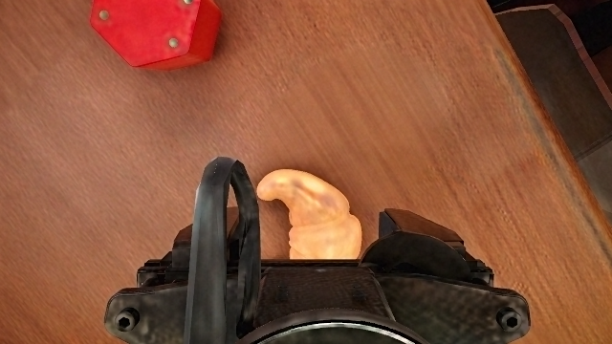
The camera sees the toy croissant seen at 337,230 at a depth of 192 millimeters.
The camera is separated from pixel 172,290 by 102 millimeters.
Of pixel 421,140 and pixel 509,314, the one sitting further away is pixel 421,140.
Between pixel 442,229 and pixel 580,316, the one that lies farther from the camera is pixel 580,316.
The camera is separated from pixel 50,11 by 196 millimeters.
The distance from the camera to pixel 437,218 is 215 millimeters.
